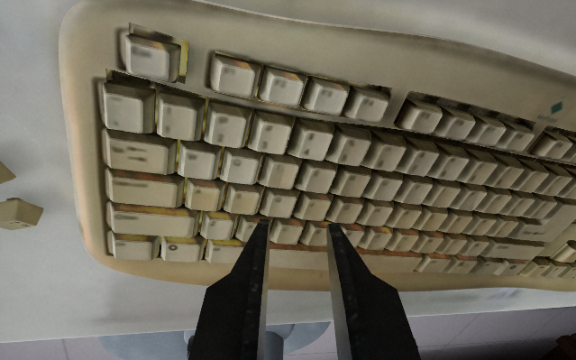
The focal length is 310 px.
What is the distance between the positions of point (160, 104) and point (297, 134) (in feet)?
0.184

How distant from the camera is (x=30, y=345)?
104.8 centimetres

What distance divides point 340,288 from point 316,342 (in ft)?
4.986

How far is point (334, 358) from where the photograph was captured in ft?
5.084

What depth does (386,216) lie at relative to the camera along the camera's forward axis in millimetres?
174

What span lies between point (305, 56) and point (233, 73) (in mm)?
29

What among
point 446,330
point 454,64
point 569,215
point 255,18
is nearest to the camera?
point 255,18

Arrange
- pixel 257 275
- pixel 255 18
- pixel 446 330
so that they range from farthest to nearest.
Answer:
1. pixel 446 330
2. pixel 255 18
3. pixel 257 275

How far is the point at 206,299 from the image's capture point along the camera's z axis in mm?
74

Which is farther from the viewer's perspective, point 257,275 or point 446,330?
point 446,330

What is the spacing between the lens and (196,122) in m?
0.120

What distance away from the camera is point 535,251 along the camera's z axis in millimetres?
222

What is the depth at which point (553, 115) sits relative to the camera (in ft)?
0.515

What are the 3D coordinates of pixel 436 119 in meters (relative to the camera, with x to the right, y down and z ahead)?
(0.067, -0.027, 0.139)

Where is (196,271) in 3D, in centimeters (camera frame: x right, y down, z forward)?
(-5.5, 5.4, 18.4)

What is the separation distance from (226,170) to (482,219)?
0.519 feet

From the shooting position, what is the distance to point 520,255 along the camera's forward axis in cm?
22.3

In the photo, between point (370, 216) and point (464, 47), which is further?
point (370, 216)

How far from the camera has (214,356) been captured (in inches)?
2.48

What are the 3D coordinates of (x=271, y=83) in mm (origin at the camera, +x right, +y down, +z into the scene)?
(-6, -36, 117)

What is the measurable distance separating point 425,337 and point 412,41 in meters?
1.836

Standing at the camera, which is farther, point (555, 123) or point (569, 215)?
point (569, 215)

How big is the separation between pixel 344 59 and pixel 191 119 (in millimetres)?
64
